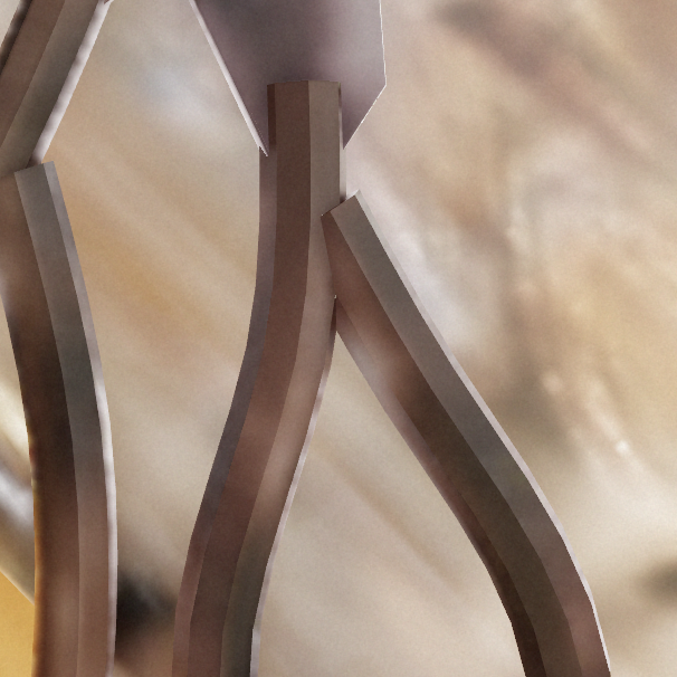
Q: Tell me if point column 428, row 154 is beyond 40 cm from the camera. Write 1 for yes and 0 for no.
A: 0
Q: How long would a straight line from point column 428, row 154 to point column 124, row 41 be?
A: 4.4 cm
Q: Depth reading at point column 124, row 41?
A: 15.8 cm
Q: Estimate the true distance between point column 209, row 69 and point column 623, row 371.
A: 6.9 cm
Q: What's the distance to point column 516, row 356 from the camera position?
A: 16.0 cm
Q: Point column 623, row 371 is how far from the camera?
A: 16.0 cm
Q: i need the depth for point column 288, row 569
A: 12.5 cm
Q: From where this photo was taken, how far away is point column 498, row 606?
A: 15.7 cm
